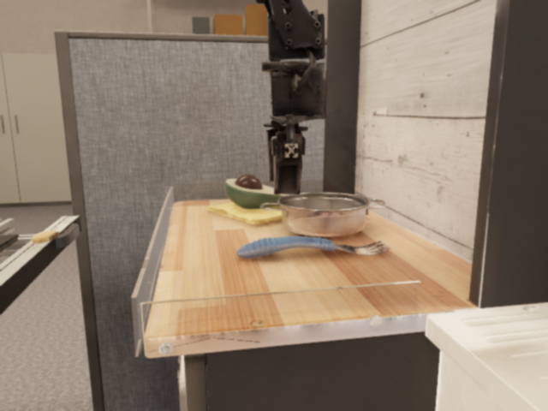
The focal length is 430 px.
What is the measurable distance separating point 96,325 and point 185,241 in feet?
1.154

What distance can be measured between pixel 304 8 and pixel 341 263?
0.204 meters

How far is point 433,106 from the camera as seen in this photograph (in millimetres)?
403

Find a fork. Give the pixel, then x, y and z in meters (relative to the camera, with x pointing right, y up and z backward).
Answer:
(266, 245), at (-0.006, -0.033, -0.357)

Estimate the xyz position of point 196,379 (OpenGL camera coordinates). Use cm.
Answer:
(-4.6, -10.3, -25.3)

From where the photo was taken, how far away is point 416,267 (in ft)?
1.121

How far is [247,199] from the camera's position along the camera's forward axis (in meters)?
0.510

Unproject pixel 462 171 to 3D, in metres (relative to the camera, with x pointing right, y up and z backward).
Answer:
(0.161, 0.029, -0.363)

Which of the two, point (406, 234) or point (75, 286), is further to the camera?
point (75, 286)

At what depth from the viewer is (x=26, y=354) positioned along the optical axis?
1329 millimetres

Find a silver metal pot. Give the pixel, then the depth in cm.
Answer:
[322,217], 41.7 cm

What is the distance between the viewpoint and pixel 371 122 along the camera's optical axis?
536mm

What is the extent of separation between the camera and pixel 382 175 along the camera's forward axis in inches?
20.13

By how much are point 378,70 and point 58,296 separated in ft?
5.542

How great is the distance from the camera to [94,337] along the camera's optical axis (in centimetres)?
67.1

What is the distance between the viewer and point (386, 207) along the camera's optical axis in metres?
0.504

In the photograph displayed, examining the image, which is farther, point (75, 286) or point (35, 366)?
point (75, 286)

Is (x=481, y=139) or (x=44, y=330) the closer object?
(x=481, y=139)

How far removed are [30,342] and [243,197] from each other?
4.111ft
